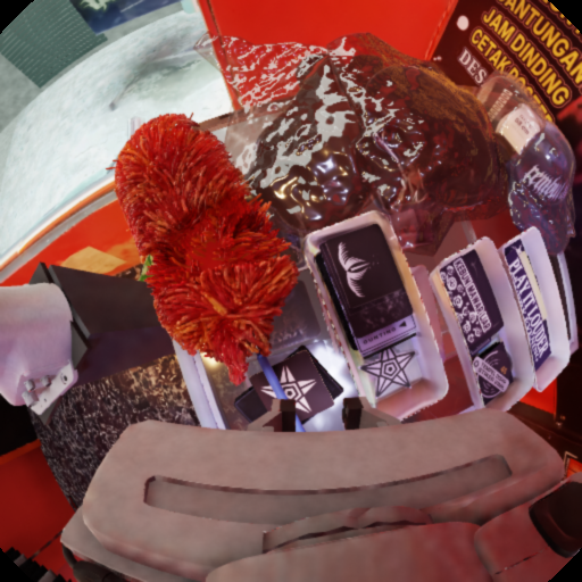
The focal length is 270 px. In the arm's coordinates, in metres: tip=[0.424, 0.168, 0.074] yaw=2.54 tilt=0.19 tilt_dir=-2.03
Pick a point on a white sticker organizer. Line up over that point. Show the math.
White sticker organizer: at (491, 262)
Spot straight below the gripper: (312, 373)
Error right in the image ~ 0.203 m
Error up in the image ~ 0.111 m
Image right, in the arm's axes = (cos(yaw), sin(yaw)) = (cos(2.54), sin(2.54)) = (-0.824, 0.566)
Image up, in the arm's axes = (-sin(yaw), cos(yaw)) = (-0.566, -0.824)
Move = error right * image right + error up * image up = 0.203 * (-0.824, 0.566) + 0.111 * (-0.566, -0.824) = (-0.230, 0.023) m
New position = tip + move = (0.424, 0.168) + (-0.230, 0.023) = (0.194, 0.191) m
Length of the move = sqrt((-0.230)**2 + 0.023**2) = 0.231 m
Lined up to begin with (within 0.02 m)? 0.231 >= 0.02, so no
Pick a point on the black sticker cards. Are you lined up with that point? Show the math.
Black sticker cards: at (363, 333)
Spot straight below the gripper: (312, 373)
Error right in the image ~ 0.046 m
Error up in the image ~ 0.040 m
Image right, in the arm's axes = (cos(yaw), sin(yaw)) = (cos(2.54), sin(2.54)) = (-0.824, 0.566)
Image up, in the arm's axes = (-sin(yaw), cos(yaw)) = (-0.566, -0.824)
Move = error right * image right + error up * image up = 0.046 * (-0.824, 0.566) + 0.040 * (-0.566, -0.824) = (-0.061, -0.007) m
New position = tip + move = (0.424, 0.168) + (-0.061, -0.007) = (0.363, 0.161) m
Length of the move = sqrt((-0.061)**2 + (-0.007)**2) = 0.061 m
Lined up (within 0.02 m)? 0.061 >= 0.02, so no
